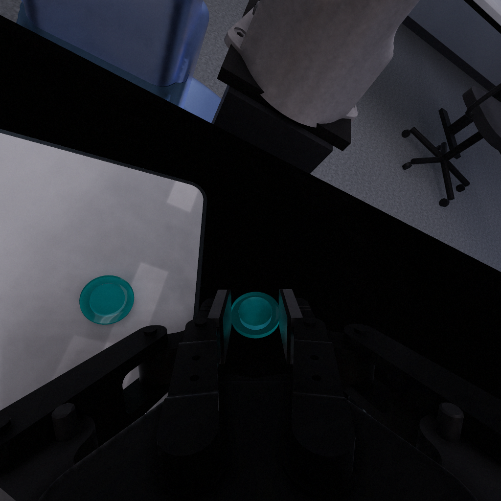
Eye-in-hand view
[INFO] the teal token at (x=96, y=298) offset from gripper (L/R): Left 90 mm.
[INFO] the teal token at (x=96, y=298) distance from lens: 162 mm.
